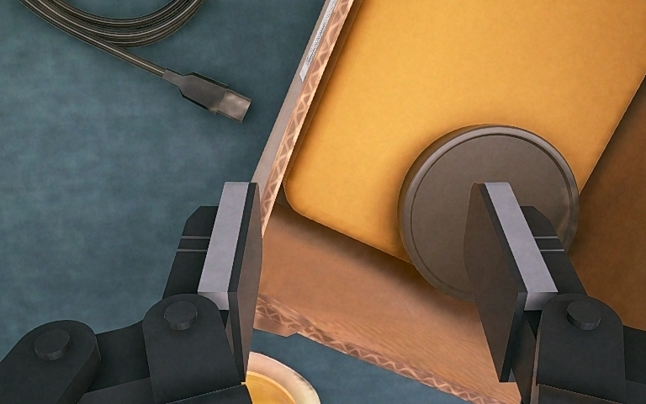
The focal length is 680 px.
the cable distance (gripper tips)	8.2 inches
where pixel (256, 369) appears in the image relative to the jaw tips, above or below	below
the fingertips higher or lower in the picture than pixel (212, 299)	higher
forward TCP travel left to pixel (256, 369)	5.0 inches
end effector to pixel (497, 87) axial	5.2 inches
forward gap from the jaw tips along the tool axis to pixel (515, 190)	4.1 inches
